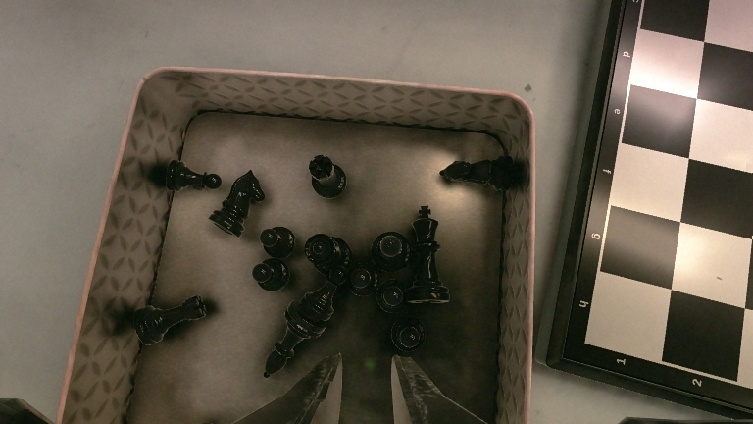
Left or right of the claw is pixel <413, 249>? right
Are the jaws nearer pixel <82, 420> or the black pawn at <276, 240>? the black pawn at <276, 240>
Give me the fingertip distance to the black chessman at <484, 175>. ~110 mm
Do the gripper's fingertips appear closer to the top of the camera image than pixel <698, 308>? no
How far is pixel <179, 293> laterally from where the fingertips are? left 95 mm
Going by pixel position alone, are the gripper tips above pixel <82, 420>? yes
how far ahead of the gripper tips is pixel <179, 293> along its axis ~71 mm
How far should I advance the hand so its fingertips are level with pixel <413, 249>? ~77 mm
